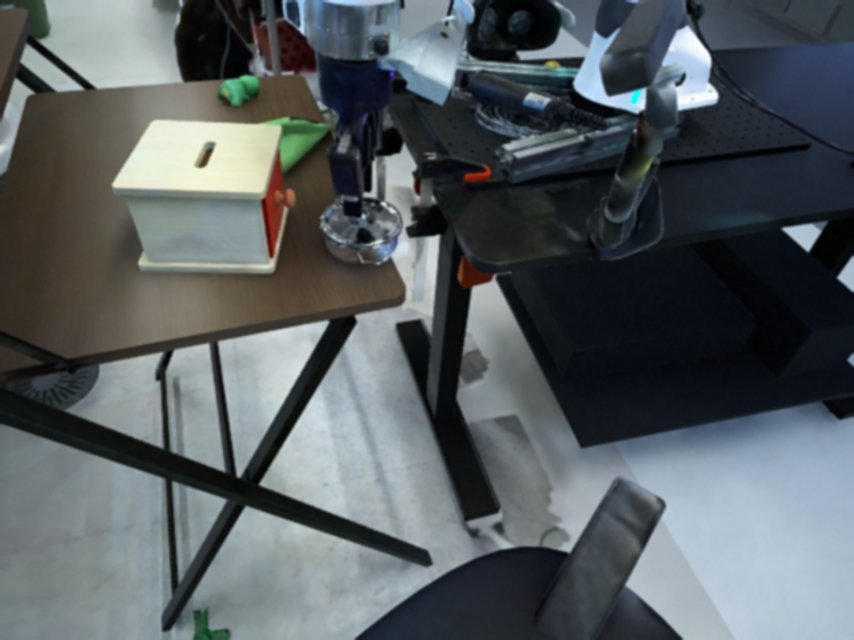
Does the wooden box located at (175, 200) fit in 30 cm of space side to side? Answer yes or no.
Answer:
Yes
Of the two, the wooden box located at (175, 200) and the green plush toy located at (240, 91), which one is farther back?
Answer:
green plush toy
